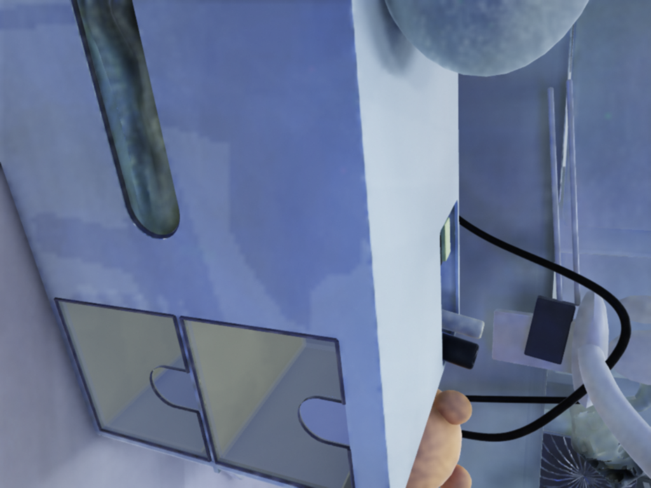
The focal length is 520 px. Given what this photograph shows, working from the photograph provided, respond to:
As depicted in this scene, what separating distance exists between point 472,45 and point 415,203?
5.5 cm

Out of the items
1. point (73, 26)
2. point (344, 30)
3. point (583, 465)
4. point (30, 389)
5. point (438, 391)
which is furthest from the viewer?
point (583, 465)

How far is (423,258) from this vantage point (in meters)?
0.167

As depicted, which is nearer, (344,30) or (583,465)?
(344,30)

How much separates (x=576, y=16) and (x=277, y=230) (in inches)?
3.18

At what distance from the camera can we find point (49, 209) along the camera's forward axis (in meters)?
0.158

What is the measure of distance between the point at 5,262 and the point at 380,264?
119 millimetres

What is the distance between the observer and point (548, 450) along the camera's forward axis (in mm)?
660

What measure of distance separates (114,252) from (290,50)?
8.4 centimetres

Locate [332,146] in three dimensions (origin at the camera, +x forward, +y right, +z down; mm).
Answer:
(112, 2, -21)

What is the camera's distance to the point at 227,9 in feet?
0.360

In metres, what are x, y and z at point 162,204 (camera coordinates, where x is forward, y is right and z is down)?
(0.147, -0.046, -0.011)

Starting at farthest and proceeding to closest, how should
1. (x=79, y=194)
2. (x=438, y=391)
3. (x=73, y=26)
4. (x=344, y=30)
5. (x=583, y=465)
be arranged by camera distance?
(x=583, y=465)
(x=438, y=391)
(x=79, y=194)
(x=73, y=26)
(x=344, y=30)

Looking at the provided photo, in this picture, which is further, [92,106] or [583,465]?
[583,465]

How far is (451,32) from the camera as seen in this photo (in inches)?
4.15

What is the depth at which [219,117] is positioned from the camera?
121 mm

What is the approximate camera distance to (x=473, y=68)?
0.116m

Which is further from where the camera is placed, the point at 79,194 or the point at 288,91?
the point at 79,194

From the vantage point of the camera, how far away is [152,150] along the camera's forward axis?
141 mm

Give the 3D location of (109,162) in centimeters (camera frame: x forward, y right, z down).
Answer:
(14.1, -5.8, -2.2)

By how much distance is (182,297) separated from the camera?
0.150 m

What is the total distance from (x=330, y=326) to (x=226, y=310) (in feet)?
0.104
